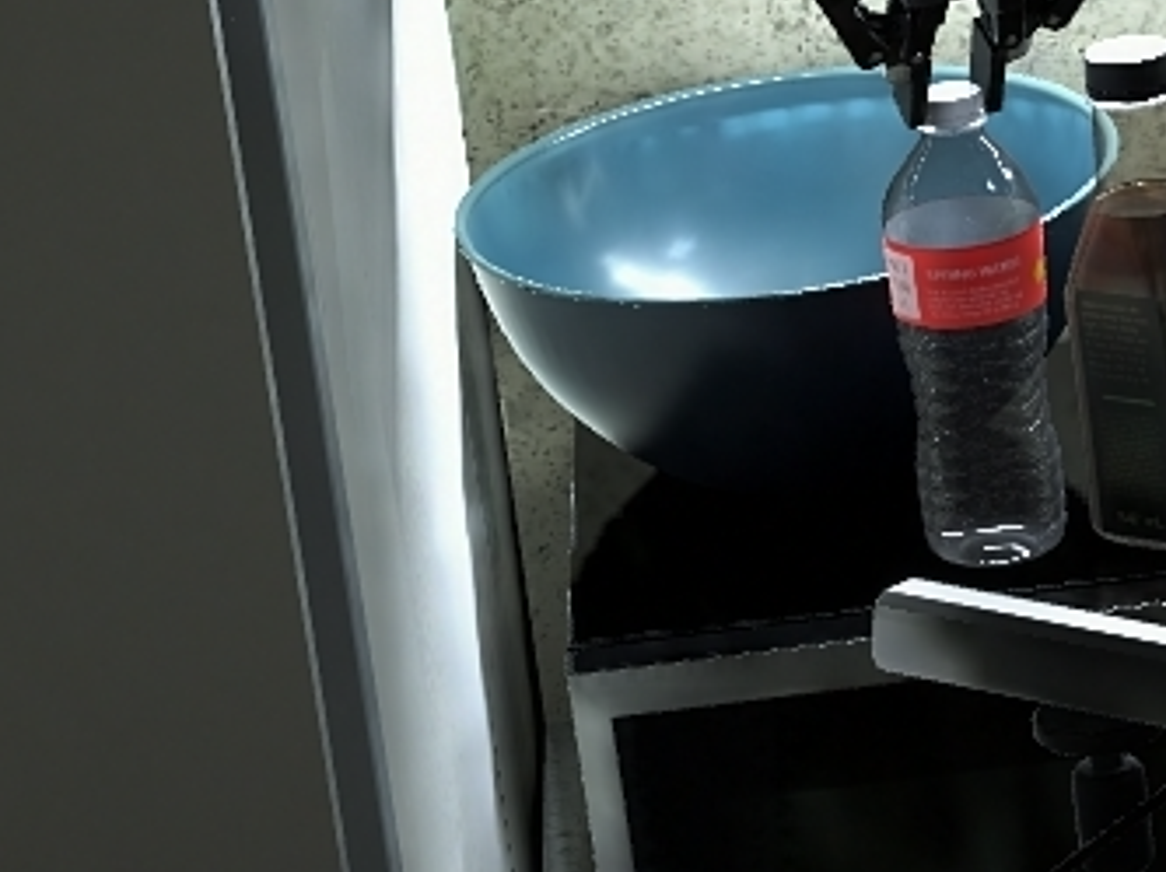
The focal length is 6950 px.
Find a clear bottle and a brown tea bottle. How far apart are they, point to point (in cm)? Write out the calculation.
Clear bottle: at (978, 516), depth ≈ 286.7 cm
Brown tea bottle: at (1146, 211), depth ≈ 288.5 cm
Gap across the image ≈ 14.4 cm
Depth gap = 288.5 − 286.7 = 1.8 cm
Total distance = √(gap across the image² + depth gap²) = √(14.4² + 1.8²) = 14.5 cm
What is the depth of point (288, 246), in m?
2.162
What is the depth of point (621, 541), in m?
3.031
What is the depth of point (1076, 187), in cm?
310.6
